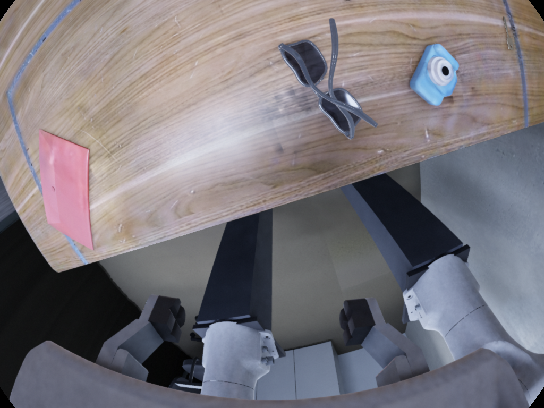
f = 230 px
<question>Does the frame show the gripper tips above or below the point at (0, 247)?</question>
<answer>below</answer>
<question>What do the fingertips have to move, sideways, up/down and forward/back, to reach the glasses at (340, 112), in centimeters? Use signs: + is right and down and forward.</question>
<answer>[9.2, -6.8, 22.1]</answer>
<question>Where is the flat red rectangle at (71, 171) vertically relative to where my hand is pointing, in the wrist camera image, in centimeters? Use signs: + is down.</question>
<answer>-0.4</answer>
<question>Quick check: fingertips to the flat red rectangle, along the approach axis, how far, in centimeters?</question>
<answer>21.8</answer>
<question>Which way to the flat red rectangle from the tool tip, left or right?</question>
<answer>left</answer>
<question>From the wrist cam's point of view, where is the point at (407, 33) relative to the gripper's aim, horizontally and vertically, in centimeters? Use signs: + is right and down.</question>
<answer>[18.9, -19.6]</answer>
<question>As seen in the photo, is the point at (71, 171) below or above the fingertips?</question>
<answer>above</answer>
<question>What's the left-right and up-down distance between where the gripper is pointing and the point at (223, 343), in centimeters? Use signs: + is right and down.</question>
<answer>[-9.7, 36.2]</answer>
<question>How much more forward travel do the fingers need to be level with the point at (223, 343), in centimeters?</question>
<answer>15.3</answer>
